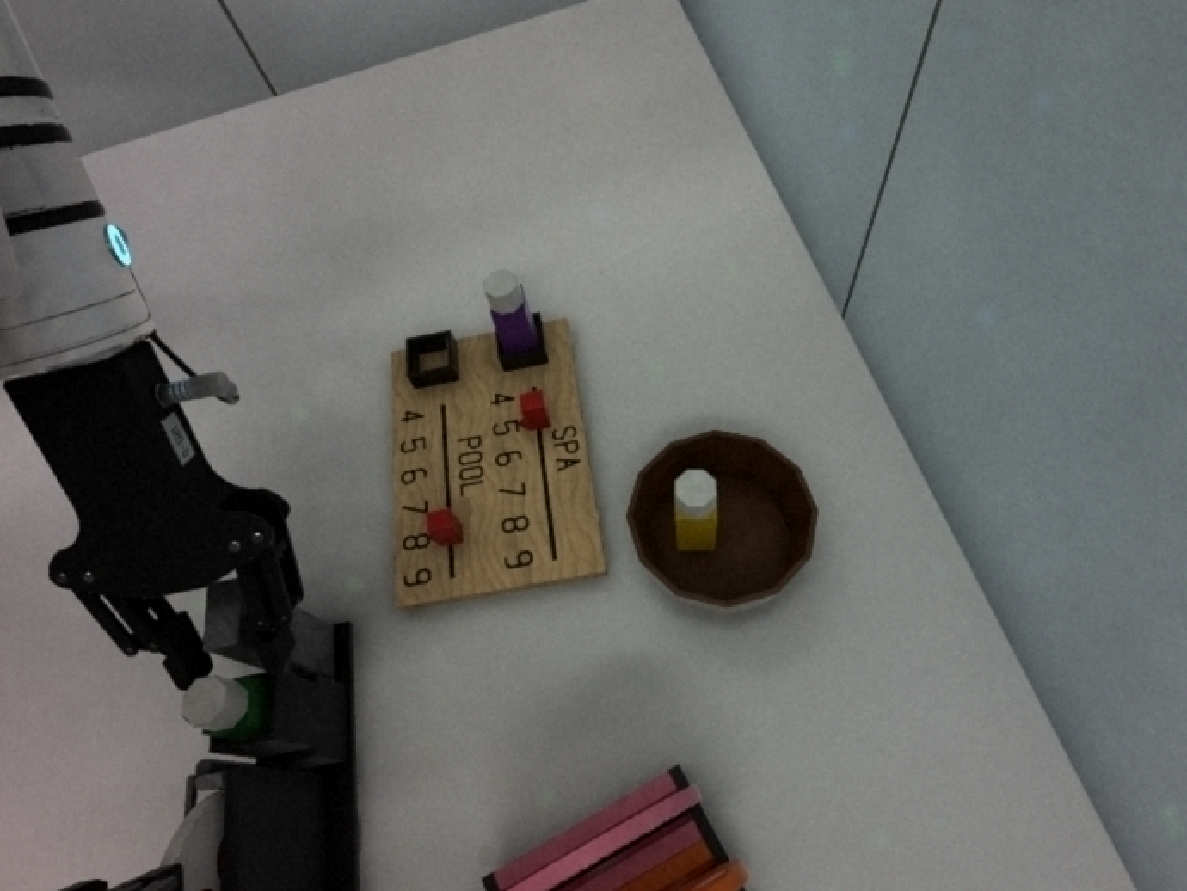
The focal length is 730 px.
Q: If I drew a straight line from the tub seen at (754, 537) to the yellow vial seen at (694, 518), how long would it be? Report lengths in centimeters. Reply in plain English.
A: As the crow flies, the tub seen at (754, 537) to the yellow vial seen at (694, 518) is 6.0 centimetres.
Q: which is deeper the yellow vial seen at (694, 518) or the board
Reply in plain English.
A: Between the yellow vial seen at (694, 518) and the board, the greater distance from the camera belongs to the board.
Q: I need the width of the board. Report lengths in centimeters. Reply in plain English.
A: The estimated width of the board is 11.7 centimetres.
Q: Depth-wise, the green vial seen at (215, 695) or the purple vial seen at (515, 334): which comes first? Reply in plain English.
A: Looking at the green vial seen at (215, 695) and the purple vial seen at (515, 334), what sits nearer the lens is the green vial.
